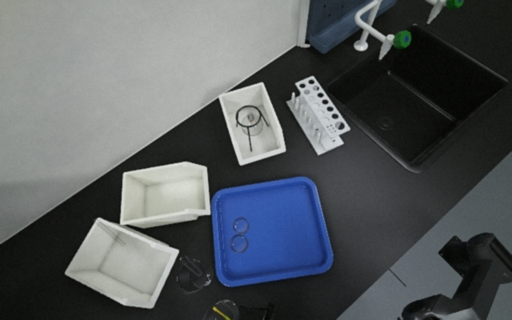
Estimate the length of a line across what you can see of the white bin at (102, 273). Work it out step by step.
Actual size ≈ 25.1 cm
Edges: (81, 244), (164, 283)
Size in the image = √((164 - 81)² + (283 - 244)²) = 92 px
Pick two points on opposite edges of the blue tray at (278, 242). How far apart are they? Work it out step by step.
Actual size ≈ 33.5 cm
Edges: (213, 239), (325, 222)
Size in the image = √((325 - 213)² + (239 - 222)²) = 113 px
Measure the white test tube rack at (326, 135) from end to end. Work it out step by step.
Actual size ≈ 26.1 cm
Edges: (296, 82), (337, 147)
Size in the image = √((337 - 296)² + (147 - 82)²) = 77 px
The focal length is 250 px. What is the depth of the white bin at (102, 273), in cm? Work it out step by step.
Depth = focal length × actual size / size in the image = 250 × 25.1 / 92 = 68.2 cm
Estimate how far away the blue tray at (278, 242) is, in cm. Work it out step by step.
Depth = focal length × actual size / size in the image = 250 × 33.5 / 113 = 74.1 cm
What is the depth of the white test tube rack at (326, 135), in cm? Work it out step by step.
Depth = focal length × actual size / size in the image = 250 × 26.1 / 77 = 84.7 cm
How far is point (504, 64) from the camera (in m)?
0.92
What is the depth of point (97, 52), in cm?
57.9
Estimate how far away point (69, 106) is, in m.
0.63
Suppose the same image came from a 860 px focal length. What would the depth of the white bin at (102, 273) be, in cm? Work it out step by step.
Depth = focal length × actual size / size in the image = 860 × 25.1 / 92 = 234.6 cm
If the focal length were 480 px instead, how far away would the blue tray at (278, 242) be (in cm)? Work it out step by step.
Depth = focal length × actual size / size in the image = 480 × 33.5 / 113 = 142.3 cm
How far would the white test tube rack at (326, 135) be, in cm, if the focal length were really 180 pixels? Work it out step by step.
Depth = focal length × actual size / size in the image = 180 × 26.1 / 77 = 61.0 cm
